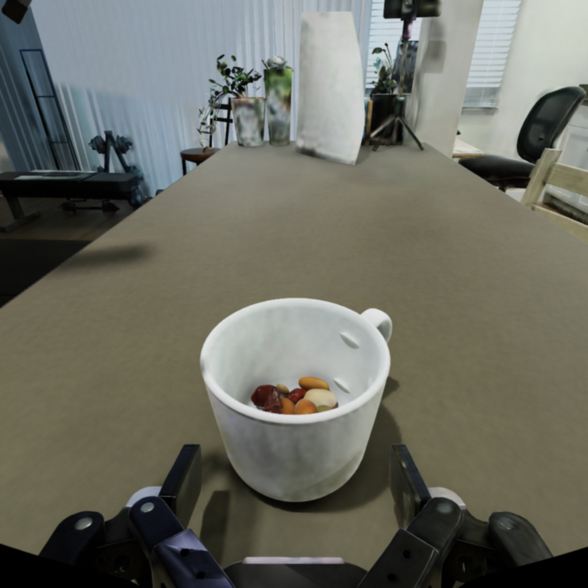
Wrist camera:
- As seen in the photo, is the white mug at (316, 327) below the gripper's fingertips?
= no
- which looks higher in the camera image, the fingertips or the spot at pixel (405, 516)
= the fingertips
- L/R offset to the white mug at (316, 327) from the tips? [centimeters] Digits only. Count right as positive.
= +1.3
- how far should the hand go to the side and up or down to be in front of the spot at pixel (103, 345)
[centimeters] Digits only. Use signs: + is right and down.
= -15.5, -1.4
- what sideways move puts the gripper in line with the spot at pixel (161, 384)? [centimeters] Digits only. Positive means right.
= -9.4
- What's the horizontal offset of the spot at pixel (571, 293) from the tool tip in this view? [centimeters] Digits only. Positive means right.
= +27.4
